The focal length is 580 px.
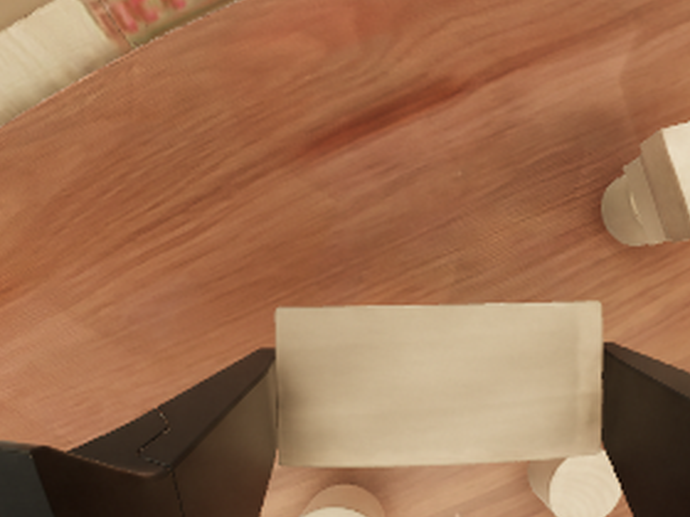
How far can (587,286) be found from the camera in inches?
8.47

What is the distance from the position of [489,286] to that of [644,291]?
6.6cm

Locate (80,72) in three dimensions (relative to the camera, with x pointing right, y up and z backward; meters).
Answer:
(-0.128, 0.091, -0.253)

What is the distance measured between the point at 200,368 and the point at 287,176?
0.270 ft

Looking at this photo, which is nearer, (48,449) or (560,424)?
(48,449)

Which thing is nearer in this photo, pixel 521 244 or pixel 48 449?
pixel 48 449

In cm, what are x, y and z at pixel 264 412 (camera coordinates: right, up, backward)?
(-1.3, -2.5, -9.3)

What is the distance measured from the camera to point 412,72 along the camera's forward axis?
0.227 m

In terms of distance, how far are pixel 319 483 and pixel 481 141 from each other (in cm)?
14.8

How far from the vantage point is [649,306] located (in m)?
0.213

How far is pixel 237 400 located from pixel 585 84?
20.6cm

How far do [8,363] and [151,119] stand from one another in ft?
0.406

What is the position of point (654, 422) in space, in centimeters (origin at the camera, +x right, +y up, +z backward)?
(4.9, -2.6, -8.1)

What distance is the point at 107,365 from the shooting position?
0.221 metres

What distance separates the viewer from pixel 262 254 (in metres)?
0.222

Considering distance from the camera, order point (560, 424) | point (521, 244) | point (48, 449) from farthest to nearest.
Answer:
point (521, 244)
point (560, 424)
point (48, 449)

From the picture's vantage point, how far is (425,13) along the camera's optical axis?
229 mm

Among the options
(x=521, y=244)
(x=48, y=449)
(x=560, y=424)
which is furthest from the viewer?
(x=521, y=244)

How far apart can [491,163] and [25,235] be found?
0.199m

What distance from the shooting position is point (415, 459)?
100 millimetres

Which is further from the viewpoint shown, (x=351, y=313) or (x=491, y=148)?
(x=491, y=148)

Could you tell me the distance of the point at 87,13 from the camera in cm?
22.3

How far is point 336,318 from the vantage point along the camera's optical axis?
10.3cm
